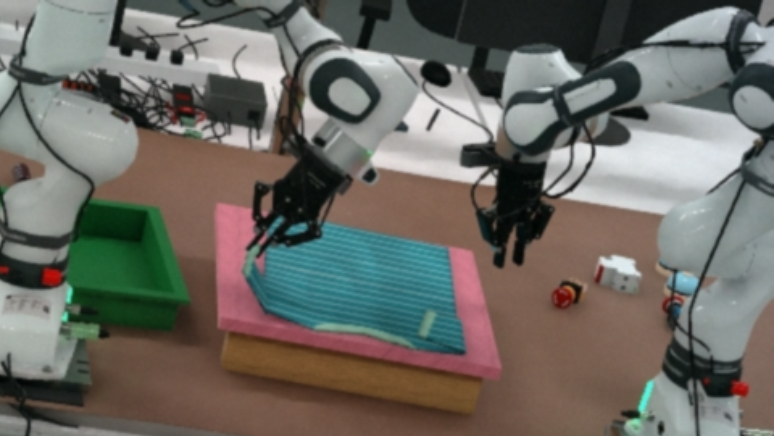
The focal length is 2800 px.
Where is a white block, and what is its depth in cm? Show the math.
Location: (623, 280)
Endpoints: (596, 268), (641, 278)
Apparent size = √((641 − 596)² + (278 − 268)²) = 46 px
True size ≈ 8.0 cm
Distance = focal length × true size / apparent size = 2800 × 8.0 / 46 = 487.0 cm
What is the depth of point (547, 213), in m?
4.463
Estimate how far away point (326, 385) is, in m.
4.306
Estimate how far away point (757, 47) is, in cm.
402.0
